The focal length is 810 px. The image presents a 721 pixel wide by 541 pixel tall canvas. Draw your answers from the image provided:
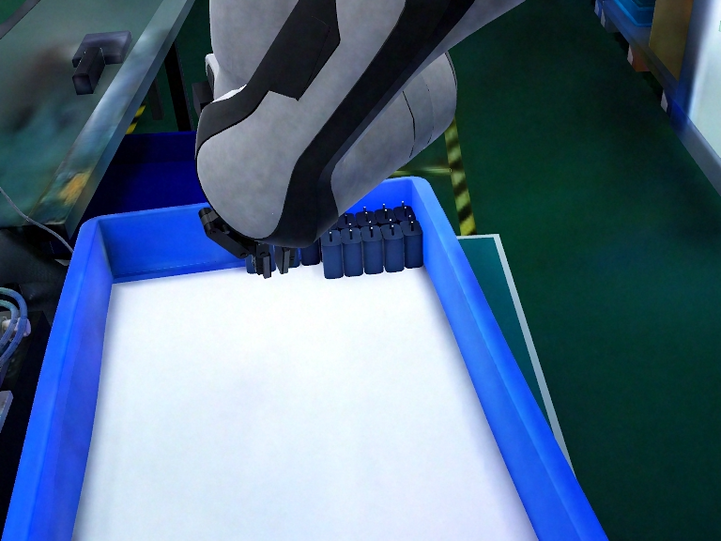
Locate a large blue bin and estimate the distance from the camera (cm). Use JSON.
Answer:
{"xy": [67, 395], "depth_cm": 73.8}

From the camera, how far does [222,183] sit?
1.486 feet

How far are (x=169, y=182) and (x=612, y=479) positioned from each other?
1295 mm

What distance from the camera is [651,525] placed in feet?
5.277

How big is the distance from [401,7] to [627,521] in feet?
4.971

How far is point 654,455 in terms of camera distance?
1.752 meters

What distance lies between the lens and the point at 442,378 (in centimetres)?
81.8

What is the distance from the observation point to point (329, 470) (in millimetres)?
723

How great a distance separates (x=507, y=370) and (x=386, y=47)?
16.13 inches

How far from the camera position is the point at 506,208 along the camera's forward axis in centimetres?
260.5

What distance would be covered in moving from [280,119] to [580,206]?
90.87 inches

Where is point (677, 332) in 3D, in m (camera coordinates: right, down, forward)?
(0.812, 0.160, 2.069)

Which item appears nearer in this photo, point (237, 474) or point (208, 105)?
point (208, 105)

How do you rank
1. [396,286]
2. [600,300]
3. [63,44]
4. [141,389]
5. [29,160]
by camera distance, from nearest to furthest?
1. [141,389]
2. [396,286]
3. [29,160]
4. [63,44]
5. [600,300]

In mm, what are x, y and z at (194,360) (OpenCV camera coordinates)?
(-177, 96, 862)

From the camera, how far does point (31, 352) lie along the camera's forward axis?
3.079 feet

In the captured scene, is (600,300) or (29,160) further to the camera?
(600,300)

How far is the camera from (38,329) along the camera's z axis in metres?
0.968
